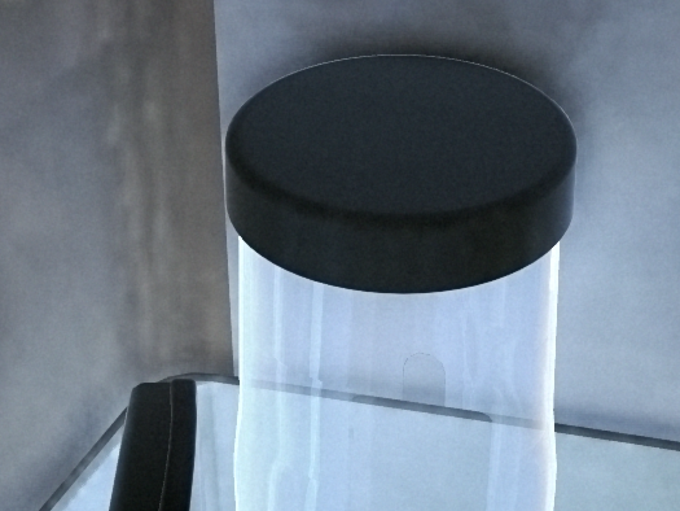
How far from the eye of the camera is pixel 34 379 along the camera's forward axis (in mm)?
259

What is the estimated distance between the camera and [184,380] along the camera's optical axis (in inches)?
6.15

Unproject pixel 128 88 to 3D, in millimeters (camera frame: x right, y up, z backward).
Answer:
(-36, 28, -262)

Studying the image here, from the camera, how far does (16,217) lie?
0.797ft

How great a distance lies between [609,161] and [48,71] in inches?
3.59

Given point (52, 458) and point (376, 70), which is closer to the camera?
point (376, 70)

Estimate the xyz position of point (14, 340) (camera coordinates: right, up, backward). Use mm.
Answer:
(-53, -14, -250)

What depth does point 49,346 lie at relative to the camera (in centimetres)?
26.2

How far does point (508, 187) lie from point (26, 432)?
0.324 feet

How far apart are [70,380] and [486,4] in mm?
98

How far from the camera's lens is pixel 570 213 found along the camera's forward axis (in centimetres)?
22.4

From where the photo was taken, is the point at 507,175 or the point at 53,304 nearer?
the point at 507,175

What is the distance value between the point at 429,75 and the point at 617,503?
0.093m

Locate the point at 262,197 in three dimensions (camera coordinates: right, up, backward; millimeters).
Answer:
(-11, 8, -213)

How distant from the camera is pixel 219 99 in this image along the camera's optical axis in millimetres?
262

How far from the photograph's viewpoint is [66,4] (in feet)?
0.797

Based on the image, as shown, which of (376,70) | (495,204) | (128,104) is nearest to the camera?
(495,204)

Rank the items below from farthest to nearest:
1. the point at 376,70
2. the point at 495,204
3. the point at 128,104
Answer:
the point at 128,104, the point at 376,70, the point at 495,204

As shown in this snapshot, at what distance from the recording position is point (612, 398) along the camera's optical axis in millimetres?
276

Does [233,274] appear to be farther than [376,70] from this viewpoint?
Yes

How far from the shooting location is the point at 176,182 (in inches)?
10.80

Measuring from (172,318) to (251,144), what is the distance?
76 millimetres

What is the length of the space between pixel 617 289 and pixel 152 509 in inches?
5.83
